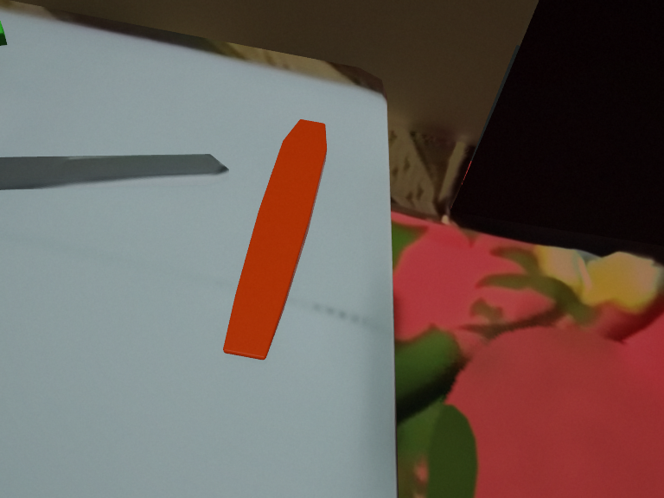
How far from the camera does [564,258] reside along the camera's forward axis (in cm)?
41.8

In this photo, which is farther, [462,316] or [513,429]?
[462,316]

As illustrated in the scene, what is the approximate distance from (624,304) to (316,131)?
32.1 centimetres

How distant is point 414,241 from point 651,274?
0.180 metres

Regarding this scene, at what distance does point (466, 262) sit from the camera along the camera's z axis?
1.330ft

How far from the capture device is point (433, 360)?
1.133 ft

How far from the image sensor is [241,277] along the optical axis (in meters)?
0.126

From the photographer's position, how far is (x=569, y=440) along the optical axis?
1.048 ft

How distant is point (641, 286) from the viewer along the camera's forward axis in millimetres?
407

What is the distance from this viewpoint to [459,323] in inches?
14.45

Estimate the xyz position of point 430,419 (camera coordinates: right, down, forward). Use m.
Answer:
(0.057, 0.098, 0.318)

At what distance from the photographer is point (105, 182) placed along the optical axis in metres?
0.144

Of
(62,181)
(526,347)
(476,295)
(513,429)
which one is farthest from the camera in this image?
(476,295)

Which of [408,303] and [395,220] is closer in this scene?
[408,303]

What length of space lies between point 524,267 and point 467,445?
153 millimetres

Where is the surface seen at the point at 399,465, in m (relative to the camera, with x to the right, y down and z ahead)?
(0.036, 0.116, 0.298)

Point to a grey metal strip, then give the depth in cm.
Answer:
[96,166], 14.6 cm

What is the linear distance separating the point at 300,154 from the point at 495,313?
26.1 centimetres
